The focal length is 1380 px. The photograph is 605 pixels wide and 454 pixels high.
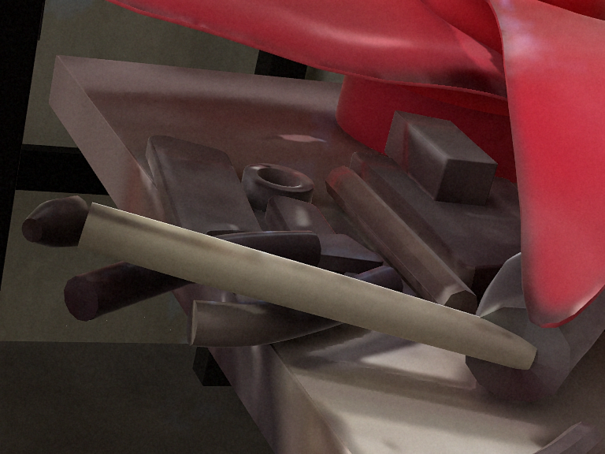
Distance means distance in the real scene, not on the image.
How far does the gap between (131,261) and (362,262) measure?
84 millimetres

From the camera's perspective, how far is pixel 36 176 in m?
1.279

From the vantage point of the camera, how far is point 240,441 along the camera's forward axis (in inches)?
53.15

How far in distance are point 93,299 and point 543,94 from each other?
0.134 metres

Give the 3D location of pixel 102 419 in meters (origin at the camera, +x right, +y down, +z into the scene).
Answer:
(-0.193, 0.186, 1.333)

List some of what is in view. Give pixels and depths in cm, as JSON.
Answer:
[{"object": "dark grey rectangular block", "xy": [450, 163], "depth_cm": 43.4}, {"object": "brownish-grey rod", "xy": [381, 232], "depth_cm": 42.1}]

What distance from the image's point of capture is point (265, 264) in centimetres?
33.7

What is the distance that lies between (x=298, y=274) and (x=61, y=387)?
1.072m

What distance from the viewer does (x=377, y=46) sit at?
47.1cm

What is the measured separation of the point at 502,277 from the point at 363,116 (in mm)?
174

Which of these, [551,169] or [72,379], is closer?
[551,169]

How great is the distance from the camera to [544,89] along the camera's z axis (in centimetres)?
37.5

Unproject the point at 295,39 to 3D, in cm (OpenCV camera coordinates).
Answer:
(-0.3, -6.3, 46.1)

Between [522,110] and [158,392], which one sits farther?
[158,392]

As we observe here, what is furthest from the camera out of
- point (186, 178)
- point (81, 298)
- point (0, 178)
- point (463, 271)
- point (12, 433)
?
point (12, 433)

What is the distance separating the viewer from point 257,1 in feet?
1.539

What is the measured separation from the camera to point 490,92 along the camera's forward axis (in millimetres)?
474

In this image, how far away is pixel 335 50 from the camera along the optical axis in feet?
1.524
